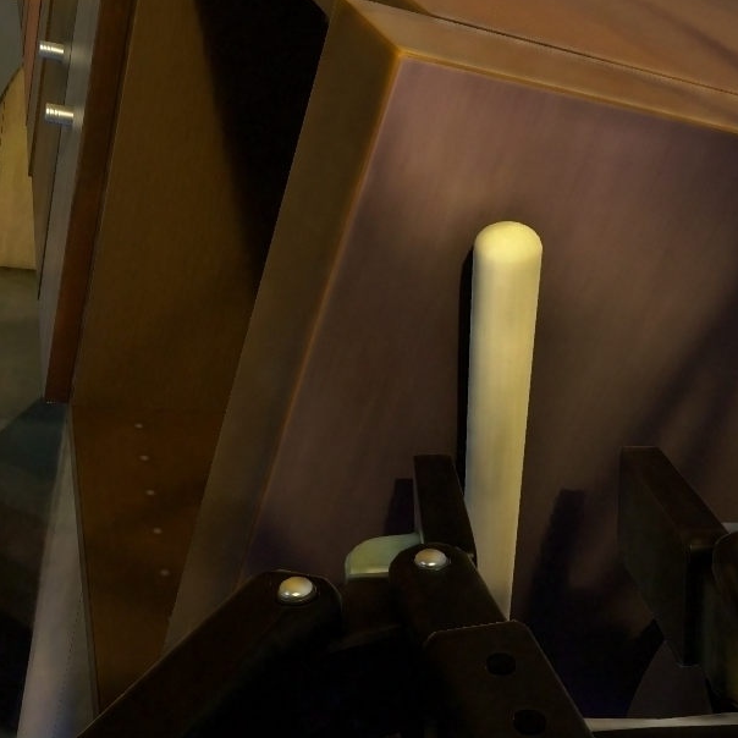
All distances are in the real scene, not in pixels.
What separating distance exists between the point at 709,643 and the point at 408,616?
0.047 meters

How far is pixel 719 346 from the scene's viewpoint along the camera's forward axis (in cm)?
19.2

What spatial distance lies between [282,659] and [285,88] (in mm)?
460

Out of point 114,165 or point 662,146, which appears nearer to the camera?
point 662,146

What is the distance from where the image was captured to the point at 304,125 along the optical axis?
0.169 m

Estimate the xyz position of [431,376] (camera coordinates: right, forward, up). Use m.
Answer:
(0.012, 0.172, -0.001)

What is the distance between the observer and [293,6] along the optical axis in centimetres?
49.9

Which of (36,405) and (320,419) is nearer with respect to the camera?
(320,419)

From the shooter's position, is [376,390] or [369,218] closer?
[369,218]

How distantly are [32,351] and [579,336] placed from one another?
1.771m

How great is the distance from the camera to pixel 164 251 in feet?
1.839

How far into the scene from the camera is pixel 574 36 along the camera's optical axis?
198mm

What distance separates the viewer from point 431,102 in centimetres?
13.9

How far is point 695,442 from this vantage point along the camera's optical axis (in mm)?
209

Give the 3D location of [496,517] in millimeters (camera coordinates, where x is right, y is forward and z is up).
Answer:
(25, 182, -29)

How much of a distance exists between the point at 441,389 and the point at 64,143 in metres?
0.504

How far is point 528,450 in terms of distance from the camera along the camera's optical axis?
193 mm
